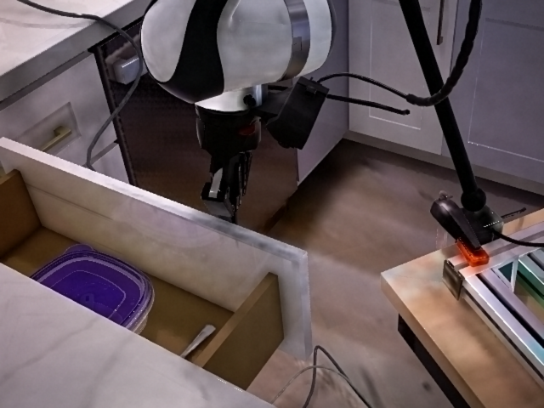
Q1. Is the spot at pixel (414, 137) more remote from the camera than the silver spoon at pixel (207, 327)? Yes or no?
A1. Yes.

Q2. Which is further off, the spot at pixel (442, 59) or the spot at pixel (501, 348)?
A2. The spot at pixel (442, 59).

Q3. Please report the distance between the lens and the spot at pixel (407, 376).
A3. 1.61 meters.

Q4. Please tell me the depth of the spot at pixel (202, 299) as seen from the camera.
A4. 0.89 meters.

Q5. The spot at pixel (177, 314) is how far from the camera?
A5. 0.87 meters.

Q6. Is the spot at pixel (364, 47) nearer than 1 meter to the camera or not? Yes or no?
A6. No.

